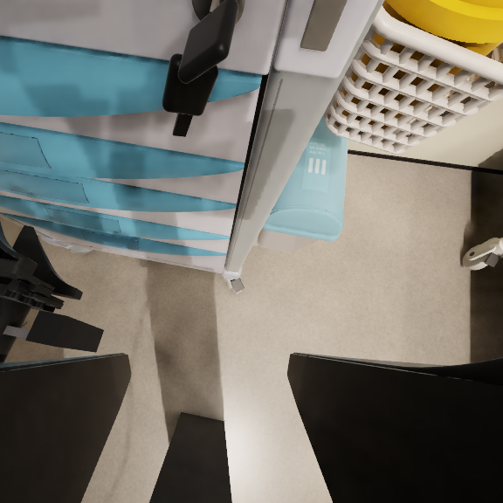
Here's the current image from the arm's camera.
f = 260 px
Is point (327,86) inside 7cm of the manipulator's finger tips? (Y/N)
=> N
The gripper tips — how far from point (73,26)? Round it.
=> The separation between the fingertips and point (73,26) measures 17cm.
